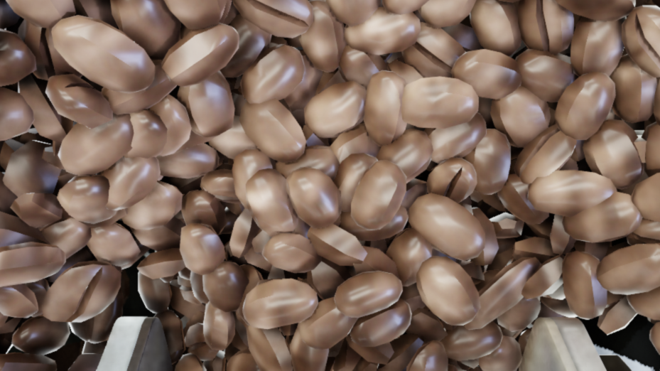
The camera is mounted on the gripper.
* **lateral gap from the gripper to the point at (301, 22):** 7 mm left
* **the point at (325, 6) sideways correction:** 4 mm left
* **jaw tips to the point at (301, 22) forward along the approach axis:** 6 mm
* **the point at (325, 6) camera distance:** 81 mm
